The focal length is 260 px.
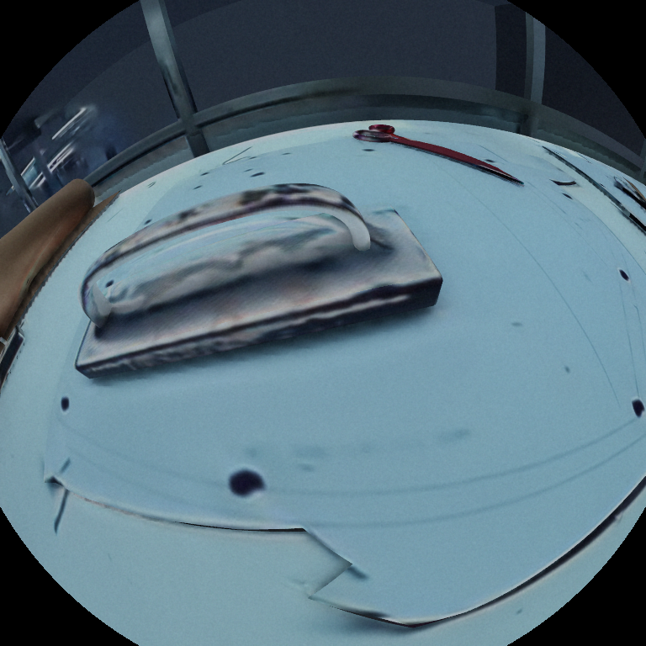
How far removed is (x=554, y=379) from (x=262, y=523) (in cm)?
16.4

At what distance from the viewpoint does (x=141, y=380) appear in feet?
0.444

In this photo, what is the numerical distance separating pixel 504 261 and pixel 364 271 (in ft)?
0.382

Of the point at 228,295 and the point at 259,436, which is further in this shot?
the point at 228,295

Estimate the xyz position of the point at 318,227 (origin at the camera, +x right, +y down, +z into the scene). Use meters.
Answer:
(-0.003, -0.062, 0.158)

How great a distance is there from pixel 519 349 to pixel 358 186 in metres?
0.210

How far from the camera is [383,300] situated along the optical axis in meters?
0.124

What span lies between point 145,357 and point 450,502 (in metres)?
0.177

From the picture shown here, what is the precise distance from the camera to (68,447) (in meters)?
0.107

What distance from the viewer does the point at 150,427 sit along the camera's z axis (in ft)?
0.377

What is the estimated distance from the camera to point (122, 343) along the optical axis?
0.126m

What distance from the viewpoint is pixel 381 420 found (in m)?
0.108

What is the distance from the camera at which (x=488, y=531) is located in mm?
67

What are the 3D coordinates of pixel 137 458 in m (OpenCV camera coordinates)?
(-0.105, 0.076, 0.104)

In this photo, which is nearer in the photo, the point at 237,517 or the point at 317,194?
the point at 237,517

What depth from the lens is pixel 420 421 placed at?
0.342ft

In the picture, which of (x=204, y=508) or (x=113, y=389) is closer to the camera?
(x=204, y=508)
